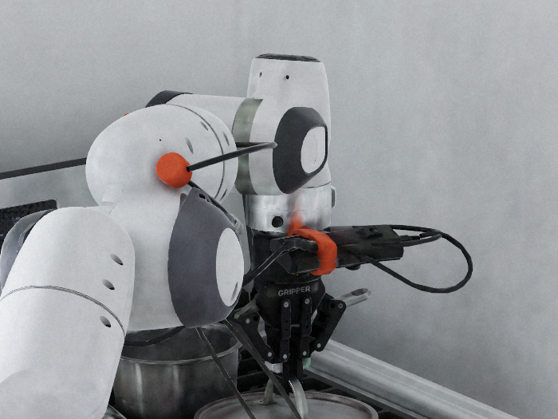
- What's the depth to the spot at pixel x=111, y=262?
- 2.53 m
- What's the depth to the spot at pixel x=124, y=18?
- 3.60 m
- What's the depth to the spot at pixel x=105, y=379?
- 2.49 m
